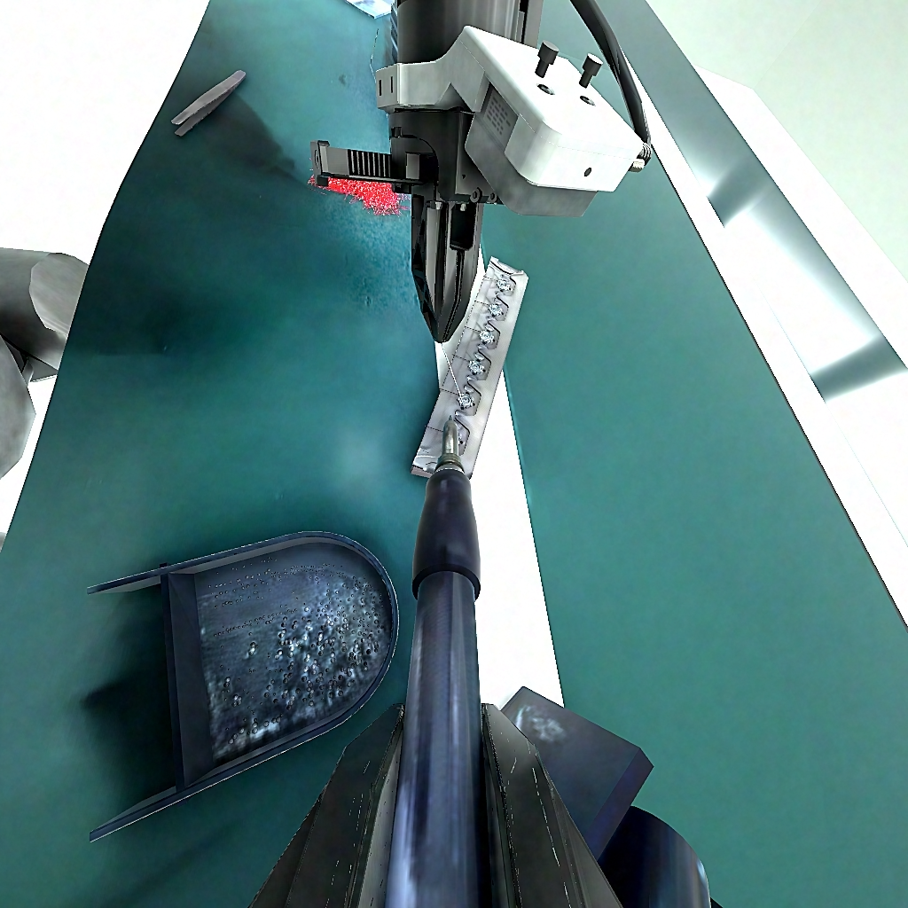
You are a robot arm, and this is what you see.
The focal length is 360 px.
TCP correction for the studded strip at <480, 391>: right 2.0 centimeters / up 7.5 centimeters
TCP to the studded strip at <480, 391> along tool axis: 17.1 centimeters
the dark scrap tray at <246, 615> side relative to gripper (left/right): left
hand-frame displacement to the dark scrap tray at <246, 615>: left 9.2 centimeters / down 2.8 centimeters / forward 8.0 centimeters
